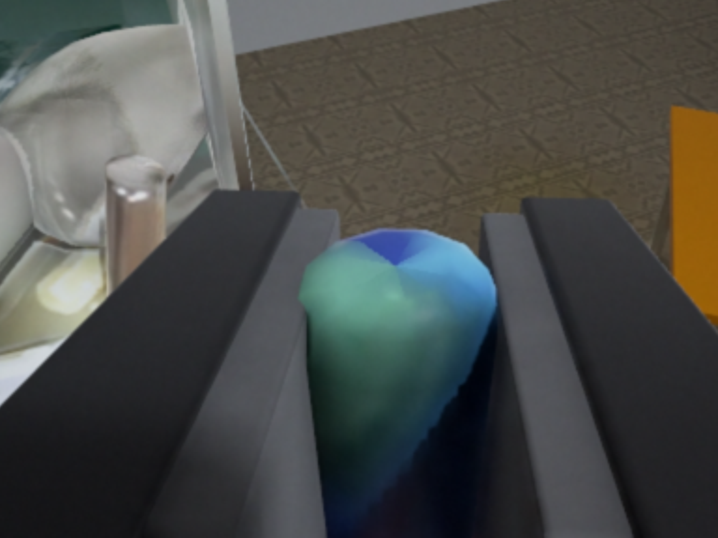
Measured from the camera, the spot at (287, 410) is 4 centimeters away.
